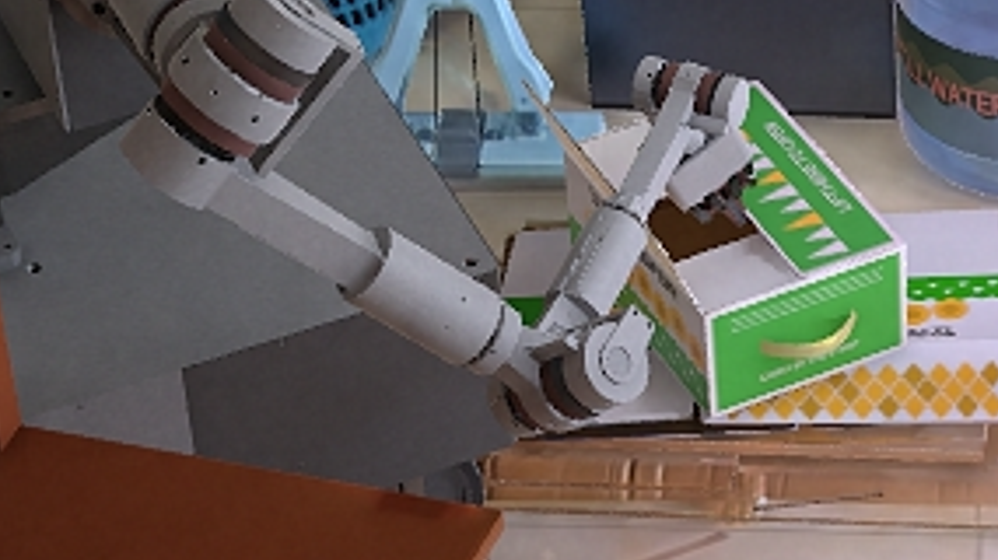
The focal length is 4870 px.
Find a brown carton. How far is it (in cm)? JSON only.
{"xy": [548, 467], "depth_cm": 443.9}
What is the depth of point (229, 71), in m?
3.683
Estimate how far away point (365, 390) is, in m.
4.077
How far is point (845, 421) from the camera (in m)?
4.423
